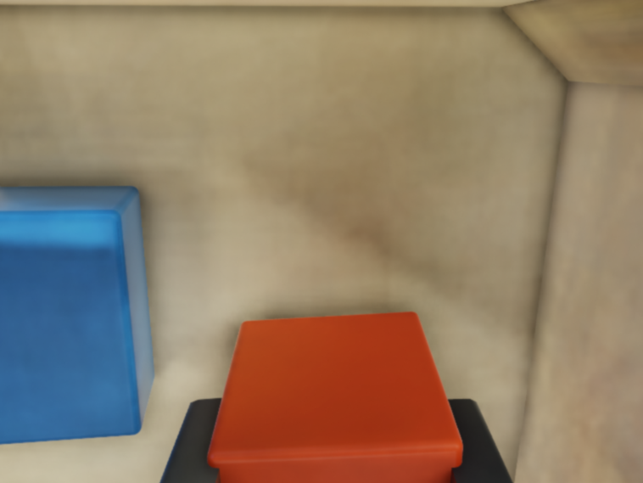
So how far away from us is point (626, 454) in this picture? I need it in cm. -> about 7.9 centimeters
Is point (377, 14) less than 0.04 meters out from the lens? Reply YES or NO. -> NO
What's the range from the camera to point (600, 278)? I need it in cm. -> about 8.3 centimeters
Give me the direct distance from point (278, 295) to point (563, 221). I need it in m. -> about 0.051 meters
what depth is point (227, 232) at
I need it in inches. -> about 3.5 inches
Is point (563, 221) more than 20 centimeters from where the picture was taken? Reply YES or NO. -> NO
